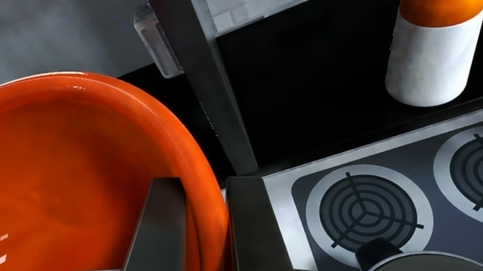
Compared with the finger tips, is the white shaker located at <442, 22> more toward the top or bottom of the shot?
Top
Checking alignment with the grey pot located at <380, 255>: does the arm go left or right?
right
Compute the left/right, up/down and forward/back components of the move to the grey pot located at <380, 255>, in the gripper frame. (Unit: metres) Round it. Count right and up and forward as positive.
0.14, -0.13, 0.17
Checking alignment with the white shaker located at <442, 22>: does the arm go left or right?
right
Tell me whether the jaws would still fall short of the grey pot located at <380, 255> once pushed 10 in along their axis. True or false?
False
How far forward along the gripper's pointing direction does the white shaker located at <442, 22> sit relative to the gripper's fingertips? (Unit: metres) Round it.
0.08
